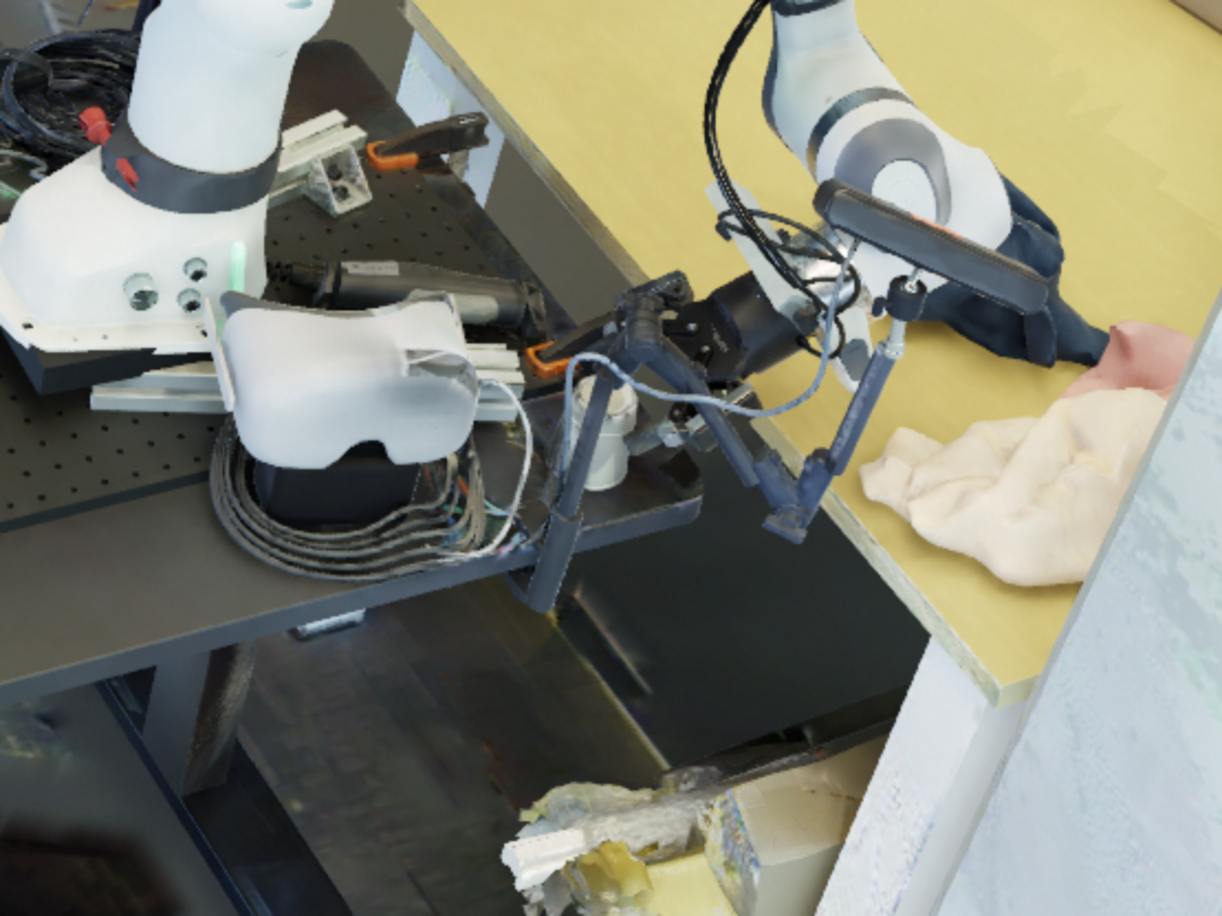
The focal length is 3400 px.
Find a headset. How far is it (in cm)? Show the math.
Pixel: (326, 408)
Edge pixels: (224, 408), (475, 408)
Size in the image = 475 - 224 = 251 px
Real size ~ 18.1 cm
Distance from the camera = focal length * real size / size in the image = 3400 * 18.1 / 251 = 245.2 cm
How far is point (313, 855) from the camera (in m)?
3.205
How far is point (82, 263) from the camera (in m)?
2.472
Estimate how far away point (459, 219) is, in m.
2.833
